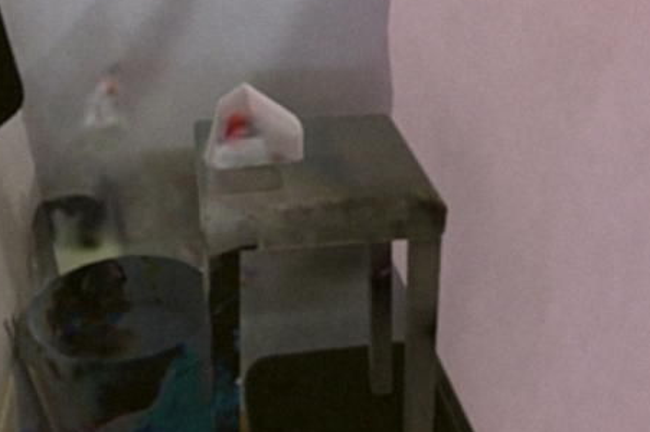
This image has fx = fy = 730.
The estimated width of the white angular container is 82 millimetres.
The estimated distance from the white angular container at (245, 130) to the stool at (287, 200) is 78 millimetres.
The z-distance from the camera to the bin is 816 millimetres.
